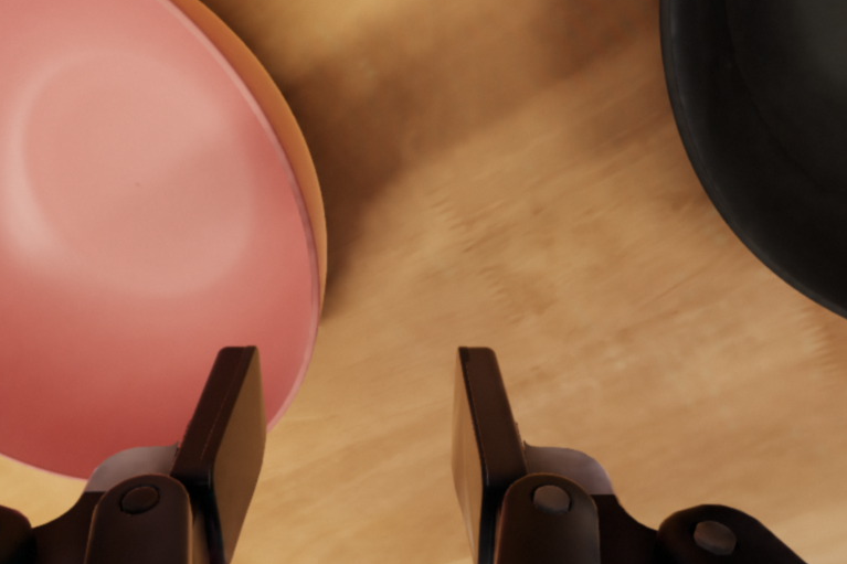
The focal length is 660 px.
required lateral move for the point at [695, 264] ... right
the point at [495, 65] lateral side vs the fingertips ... right
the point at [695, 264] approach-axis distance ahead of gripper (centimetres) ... 9
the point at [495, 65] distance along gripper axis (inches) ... 4
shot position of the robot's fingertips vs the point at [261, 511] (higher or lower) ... higher
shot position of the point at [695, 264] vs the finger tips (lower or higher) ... higher
